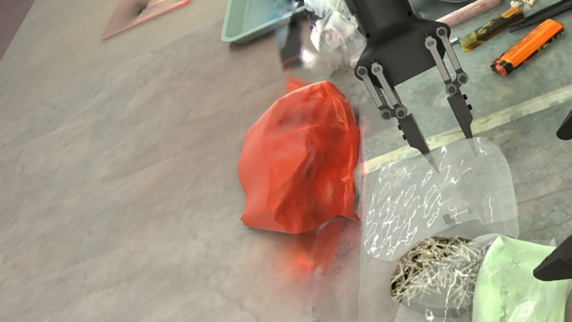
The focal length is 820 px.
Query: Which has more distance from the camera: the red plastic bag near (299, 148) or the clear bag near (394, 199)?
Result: the red plastic bag
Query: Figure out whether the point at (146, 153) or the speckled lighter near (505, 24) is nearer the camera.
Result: the speckled lighter near (505, 24)
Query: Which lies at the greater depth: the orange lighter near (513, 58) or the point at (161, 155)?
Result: the point at (161, 155)
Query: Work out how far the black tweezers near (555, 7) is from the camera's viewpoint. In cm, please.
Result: 87.5 centimeters
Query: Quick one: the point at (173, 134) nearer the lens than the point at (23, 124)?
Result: yes
